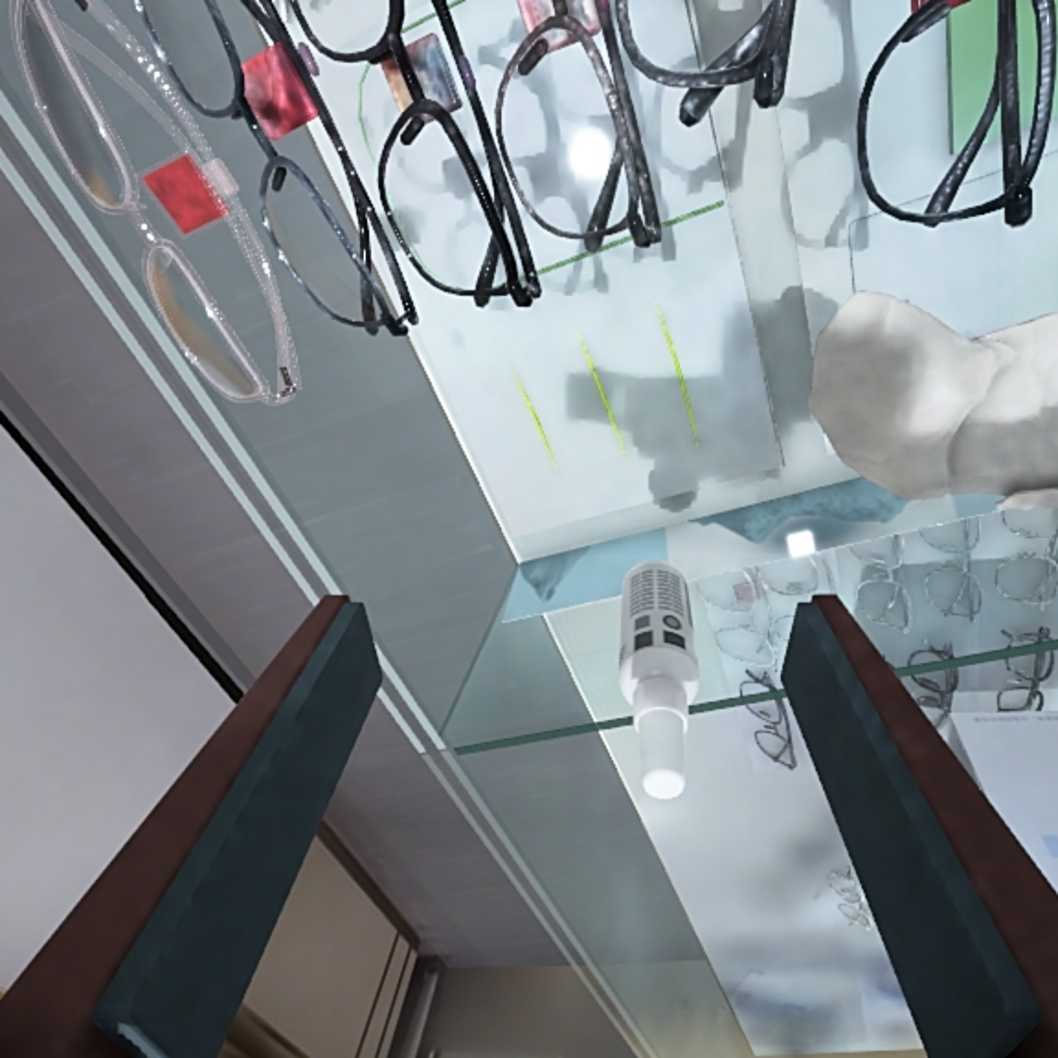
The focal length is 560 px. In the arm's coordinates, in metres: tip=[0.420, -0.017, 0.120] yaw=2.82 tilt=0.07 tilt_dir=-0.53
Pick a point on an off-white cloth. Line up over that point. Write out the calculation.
Off-white cloth: at (921, 427)
Where the gripper would land: (610, 398)
Gap right in the image: about 0.120 m
Gap up in the image: about -0.002 m
Image right, in the arm's axes = (cos(yaw), sin(yaw)) = (cos(2.82), sin(2.82)) = (-0.949, 0.316)
Image up, in the arm's axes = (-sin(yaw), cos(yaw)) = (-0.316, -0.949)
Move = gap right * image right + gap up * image up = 0.120 * (-0.949, 0.316) + (-0.002) * (-0.316, -0.949) = (-0.113, 0.040) m
New position = tip + move = (0.420, -0.017) + (-0.113, 0.040) = (0.307, 0.023) m
Length of the move = sqrt((-0.113)^2 + 0.040^2) = 0.120 m
Already lined up (within 0.02 m)? 0.120 >= 0.02, so no
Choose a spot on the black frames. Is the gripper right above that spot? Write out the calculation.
Black frames: at (919, 107)
Where the gripper would land: (610, 398)
Gap right in the image: about 0.093 m
Gap up in the image: about 0.096 m
Image right, in the arm's axes = (cos(yaw), sin(yaw)) = (cos(2.82), sin(2.82)) = (-0.949, 0.316)
Image up, in the arm's axes = (-sin(yaw), cos(yaw)) = (-0.316, -0.949)
Move = gap right * image right + gap up * image up = 0.093 * (-0.949, 0.316) + 0.096 * (-0.316, -0.949) = (-0.119, -0.062) m
New position = tip + move = (0.420, -0.017) + (-0.119, -0.062) = (0.301, -0.079) m
Length of the move = sqrt((-0.119)^2 + (-0.062)^2) = 0.134 m
Lined up (within 0.02 m)? 0.134 >= 0.02, so no
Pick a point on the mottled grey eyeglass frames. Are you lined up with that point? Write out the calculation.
Mottled grey eyeglass frames: at (577, 184)
Where the gripper would land: (610, 398)
Gap right in the image: about -0.011 m
Gap up in the image: about 0.077 m
Image right, in the arm's axes = (cos(yaw), sin(yaw)) = (cos(2.82), sin(2.82)) = (-0.949, 0.316)
Image up, in the arm's axes = (-sin(yaw), cos(yaw)) = (-0.316, -0.949)
Move = gap right * image right + gap up * image up = -0.011 * (-0.949, 0.316) + 0.077 * (-0.316, -0.949) = (-0.014, -0.077) m
New position = tip + move = (0.420, -0.017) + (-0.014, -0.077) = (0.406, -0.094) m
Length of the move = sqrt((-0.014)^2 + (-0.077)^2) = 0.078 m
Lined up (within 0.02 m)? 0.078 >= 0.02, so no
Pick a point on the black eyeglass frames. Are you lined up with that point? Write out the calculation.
Black eyeglass frames: at (439, 191)
Where the gripper would land: (610, 398)
Gap right in the image: about -0.056 m
Gap up in the image: about 0.075 m
Image right, in the arm's axes = (cos(yaw), sin(yaw)) = (cos(2.82), sin(2.82)) = (-0.949, 0.316)
Image up, in the arm's axes = (-sin(yaw), cos(yaw)) = (-0.316, -0.949)
Move = gap right * image right + gap up * image up = -0.056 * (-0.949, 0.316) + 0.075 * (-0.316, -0.949) = (0.029, -0.089) m
New position = tip + move = (0.420, -0.017) + (0.029, -0.089) = (0.449, -0.106) m
Length of the move = sqrt(0.029^2 + (-0.089)^2) = 0.094 m
Lined up (within 0.02 m)? 0.094 >= 0.02, so no
